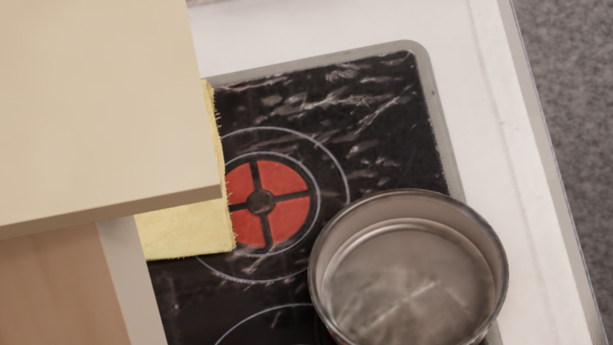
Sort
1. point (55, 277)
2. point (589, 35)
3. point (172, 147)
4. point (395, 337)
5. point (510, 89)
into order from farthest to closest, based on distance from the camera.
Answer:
point (589, 35)
point (510, 89)
point (395, 337)
point (55, 277)
point (172, 147)

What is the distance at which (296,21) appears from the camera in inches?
47.53

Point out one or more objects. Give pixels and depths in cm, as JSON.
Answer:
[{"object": "silver metal pot", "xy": [380, 292], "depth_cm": 111.8}]

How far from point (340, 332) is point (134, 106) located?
41.5 cm

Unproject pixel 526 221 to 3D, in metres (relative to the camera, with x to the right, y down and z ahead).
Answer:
(0.113, 0.025, 1.139)

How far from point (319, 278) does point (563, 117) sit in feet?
2.74

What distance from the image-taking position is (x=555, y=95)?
192.0 centimetres

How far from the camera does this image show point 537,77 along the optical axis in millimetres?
1930

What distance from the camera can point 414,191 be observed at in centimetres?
111.4

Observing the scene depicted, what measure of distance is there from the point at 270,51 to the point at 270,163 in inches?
2.85

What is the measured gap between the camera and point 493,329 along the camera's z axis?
43.52 inches

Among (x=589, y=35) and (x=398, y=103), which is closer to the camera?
(x=398, y=103)

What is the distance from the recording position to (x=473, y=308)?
43.72 inches

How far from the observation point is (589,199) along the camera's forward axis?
1.87 metres

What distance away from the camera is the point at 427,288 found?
1.12m

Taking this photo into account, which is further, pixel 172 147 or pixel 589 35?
pixel 589 35

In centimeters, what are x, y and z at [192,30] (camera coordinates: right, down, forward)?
(-6.2, -7.8, 120.8)

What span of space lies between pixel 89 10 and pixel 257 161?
468 millimetres
